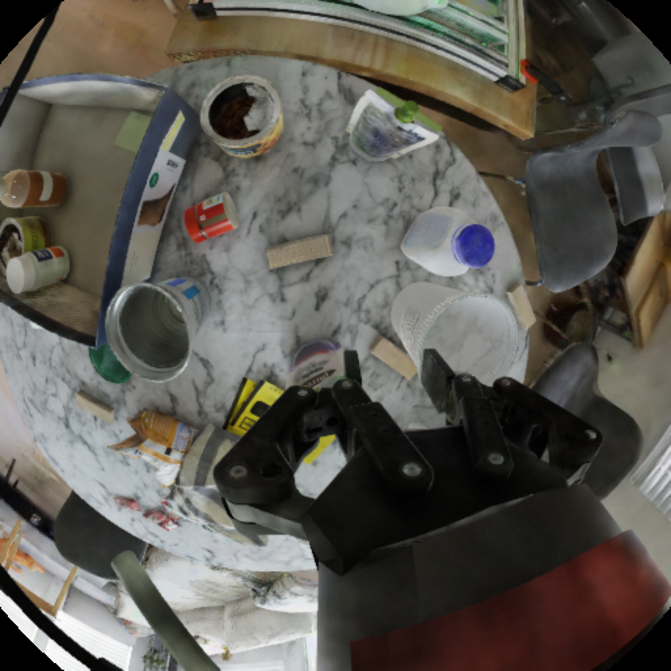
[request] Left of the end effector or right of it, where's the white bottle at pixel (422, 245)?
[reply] Right.
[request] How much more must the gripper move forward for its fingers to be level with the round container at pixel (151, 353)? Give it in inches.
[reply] 4.1 inches.
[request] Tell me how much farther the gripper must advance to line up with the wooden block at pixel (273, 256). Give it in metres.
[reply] 0.189 metres.
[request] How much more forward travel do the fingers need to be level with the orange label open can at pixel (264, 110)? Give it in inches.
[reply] 7.0 inches.
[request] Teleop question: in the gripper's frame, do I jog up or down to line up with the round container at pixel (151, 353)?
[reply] Down.
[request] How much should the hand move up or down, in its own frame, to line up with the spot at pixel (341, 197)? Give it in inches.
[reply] Up by 4.5 inches.
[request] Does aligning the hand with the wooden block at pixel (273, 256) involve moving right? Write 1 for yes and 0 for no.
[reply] 0
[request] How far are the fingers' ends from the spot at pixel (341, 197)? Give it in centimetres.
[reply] 24.1 centimetres.
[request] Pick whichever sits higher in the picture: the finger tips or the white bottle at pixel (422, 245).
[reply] The white bottle at pixel (422, 245).
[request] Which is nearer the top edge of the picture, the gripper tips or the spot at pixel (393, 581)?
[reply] The gripper tips.
